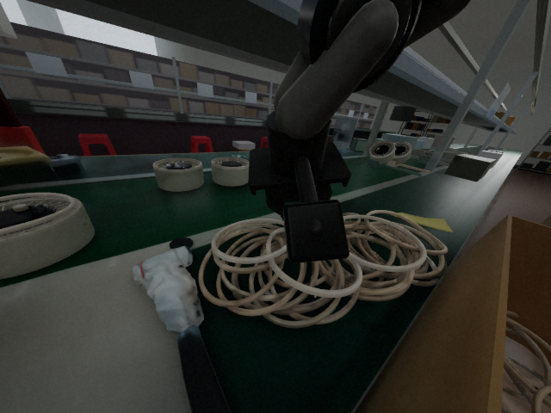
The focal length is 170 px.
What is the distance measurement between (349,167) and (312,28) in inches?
41.59

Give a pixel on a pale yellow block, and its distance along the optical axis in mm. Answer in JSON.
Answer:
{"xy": [20, 165], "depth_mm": 460}

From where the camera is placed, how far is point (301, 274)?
241 mm

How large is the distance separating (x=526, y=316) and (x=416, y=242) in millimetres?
284

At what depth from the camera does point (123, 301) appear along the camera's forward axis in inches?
8.87

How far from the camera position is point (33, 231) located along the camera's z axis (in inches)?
9.33

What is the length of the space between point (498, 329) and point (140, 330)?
34.0 cm

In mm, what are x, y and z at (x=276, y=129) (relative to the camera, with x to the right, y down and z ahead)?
(1, -63, 135)

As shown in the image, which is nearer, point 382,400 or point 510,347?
point 382,400

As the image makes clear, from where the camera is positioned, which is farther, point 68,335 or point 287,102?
point 68,335

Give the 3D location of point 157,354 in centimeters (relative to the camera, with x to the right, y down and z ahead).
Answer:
(-12.9, 16.3, 18.2)

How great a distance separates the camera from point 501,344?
113 millimetres

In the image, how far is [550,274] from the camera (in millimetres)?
280

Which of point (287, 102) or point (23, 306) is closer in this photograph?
point (287, 102)

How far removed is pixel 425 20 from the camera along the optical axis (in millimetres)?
95

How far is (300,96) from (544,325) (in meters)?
0.575

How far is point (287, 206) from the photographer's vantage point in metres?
0.118

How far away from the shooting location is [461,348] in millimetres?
134

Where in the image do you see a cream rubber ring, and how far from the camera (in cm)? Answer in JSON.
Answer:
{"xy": [262, 258], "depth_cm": 20.9}
